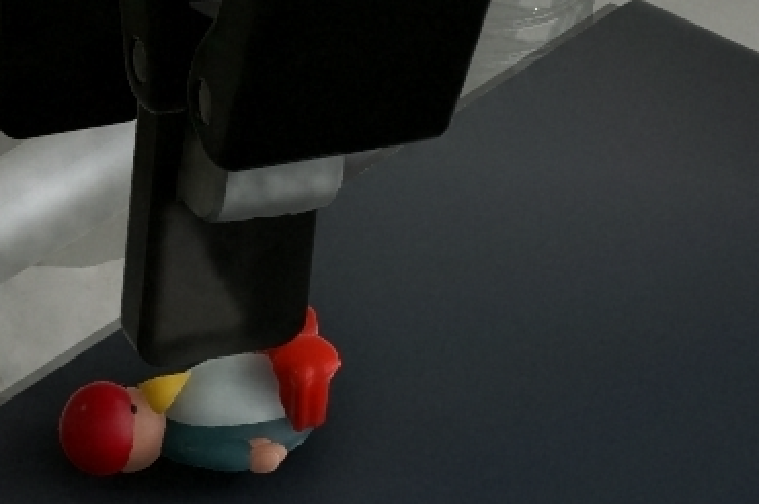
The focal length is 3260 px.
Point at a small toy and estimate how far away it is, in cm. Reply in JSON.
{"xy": [253, 423], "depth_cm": 43.6}
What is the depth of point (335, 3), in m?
0.33
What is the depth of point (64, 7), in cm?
42.3
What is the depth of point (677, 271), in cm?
48.8
